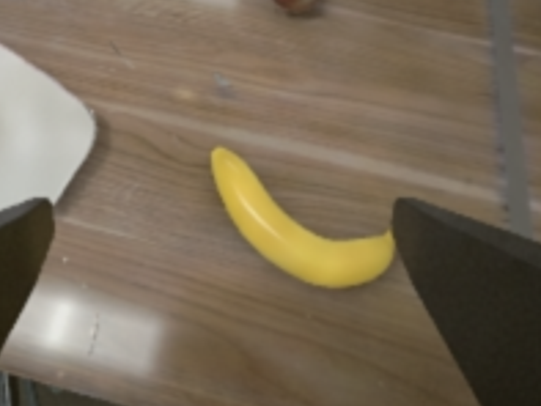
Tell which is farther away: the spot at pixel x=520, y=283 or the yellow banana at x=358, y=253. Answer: I think the yellow banana at x=358, y=253.
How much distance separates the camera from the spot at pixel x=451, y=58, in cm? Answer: About 43.9 centimetres.
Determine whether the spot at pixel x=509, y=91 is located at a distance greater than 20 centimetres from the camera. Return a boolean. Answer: True
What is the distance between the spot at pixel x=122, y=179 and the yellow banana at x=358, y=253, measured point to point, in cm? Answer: Looks like 19.5 centimetres.
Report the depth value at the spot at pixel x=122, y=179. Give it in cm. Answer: I'd estimate 34.0 centimetres.
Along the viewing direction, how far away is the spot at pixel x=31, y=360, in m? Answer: I'd estimate 0.295 metres.
